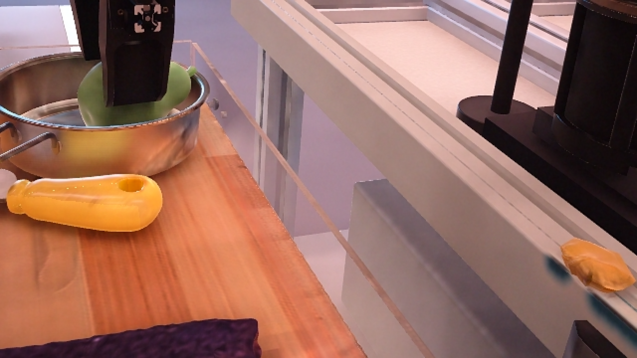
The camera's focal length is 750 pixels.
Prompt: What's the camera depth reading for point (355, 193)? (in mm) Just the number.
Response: 718

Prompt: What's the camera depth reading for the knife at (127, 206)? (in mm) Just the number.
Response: 273

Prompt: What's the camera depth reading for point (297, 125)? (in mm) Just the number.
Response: 776

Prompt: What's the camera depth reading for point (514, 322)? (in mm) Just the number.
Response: 545

